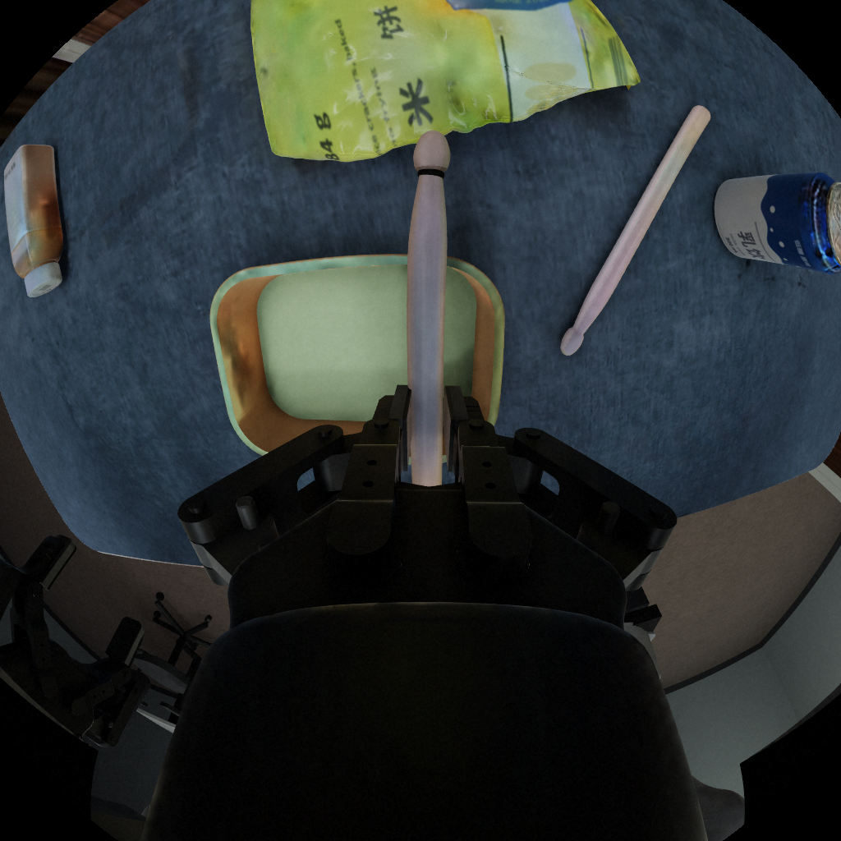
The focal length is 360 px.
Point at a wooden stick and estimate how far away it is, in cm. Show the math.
Position in the image: (422, 363)
Edge pixels: (406, 307), (445, 308)
Size in pixels = sqrt((445 - 406)^2 + (308 - 307)^2) = 39 px
Actual size ≈ 1.5 cm
Distance = focal length * actual size / size in pixels = 360 * 1.5 / 39 = 13.8 cm
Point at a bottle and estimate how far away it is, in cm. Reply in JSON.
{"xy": [53, 251], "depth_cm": 17.3}
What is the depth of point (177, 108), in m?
0.150
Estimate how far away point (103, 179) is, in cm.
16.8
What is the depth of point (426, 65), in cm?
11.6
